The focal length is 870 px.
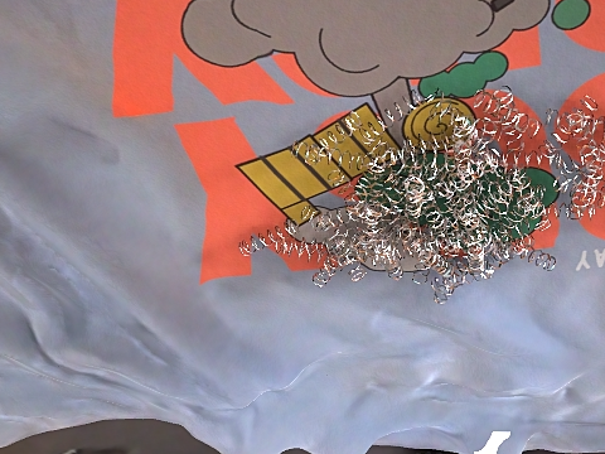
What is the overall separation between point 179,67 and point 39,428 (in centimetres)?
18.5

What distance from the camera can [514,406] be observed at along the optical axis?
0.317m

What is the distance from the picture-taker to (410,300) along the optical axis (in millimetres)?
273

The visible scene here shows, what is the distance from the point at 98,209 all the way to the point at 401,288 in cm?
9.5

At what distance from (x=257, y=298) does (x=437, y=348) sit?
0.064 metres

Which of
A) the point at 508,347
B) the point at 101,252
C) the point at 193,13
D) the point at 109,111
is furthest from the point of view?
the point at 508,347

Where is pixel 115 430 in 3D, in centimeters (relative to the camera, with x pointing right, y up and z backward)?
(-7.4, -8.0, -34.5)

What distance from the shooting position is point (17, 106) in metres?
0.221

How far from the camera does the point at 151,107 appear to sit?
0.729ft

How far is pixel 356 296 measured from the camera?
27.5cm

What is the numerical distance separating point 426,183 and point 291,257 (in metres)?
0.055

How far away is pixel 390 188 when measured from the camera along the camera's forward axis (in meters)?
0.232

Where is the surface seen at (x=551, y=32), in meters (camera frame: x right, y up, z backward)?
(0.058, 0.046, -0.200)

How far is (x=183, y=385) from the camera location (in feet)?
0.924

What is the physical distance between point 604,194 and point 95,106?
0.135 m

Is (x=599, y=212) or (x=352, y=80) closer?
(x=352, y=80)

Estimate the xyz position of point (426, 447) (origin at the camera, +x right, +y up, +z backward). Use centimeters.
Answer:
(4.9, -8.6, -33.8)

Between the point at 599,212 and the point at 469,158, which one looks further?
the point at 599,212

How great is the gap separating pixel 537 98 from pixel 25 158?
0.443 ft

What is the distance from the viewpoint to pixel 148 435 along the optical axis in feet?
1.139

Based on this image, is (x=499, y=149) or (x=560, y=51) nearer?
(x=560, y=51)

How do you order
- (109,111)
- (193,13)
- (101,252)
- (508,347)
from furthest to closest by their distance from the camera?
(508,347), (101,252), (109,111), (193,13)

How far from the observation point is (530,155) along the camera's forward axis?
22.6cm
